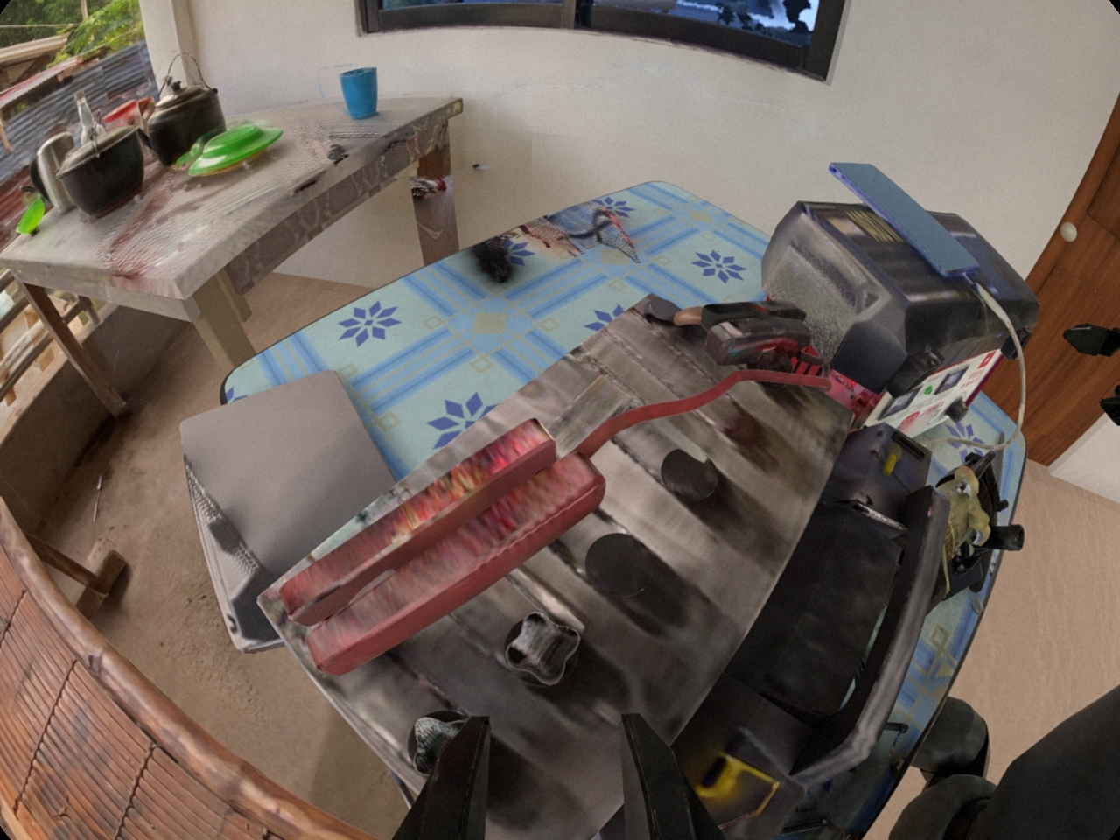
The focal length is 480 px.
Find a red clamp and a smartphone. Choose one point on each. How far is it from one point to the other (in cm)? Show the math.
Red clamp: pixel (458, 512), depth ≈ 12.9 cm
Smartphone: pixel (955, 257), depth ≈ 30.0 cm
Gap across the image ≈ 41.2 cm
Depth gap = 30.0 - 12.9 = 17.1 cm
Straight-line distance = √(gap across the image² + depth gap²) = √(41.2² + 17.1²) = 44.6 cm
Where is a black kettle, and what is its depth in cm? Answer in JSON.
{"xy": [168, 137], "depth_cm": 74.9}
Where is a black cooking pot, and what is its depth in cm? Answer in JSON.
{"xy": [90, 182], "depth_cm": 56.8}
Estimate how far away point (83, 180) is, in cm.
55.3
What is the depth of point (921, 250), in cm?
30.0
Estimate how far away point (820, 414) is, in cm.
21.4
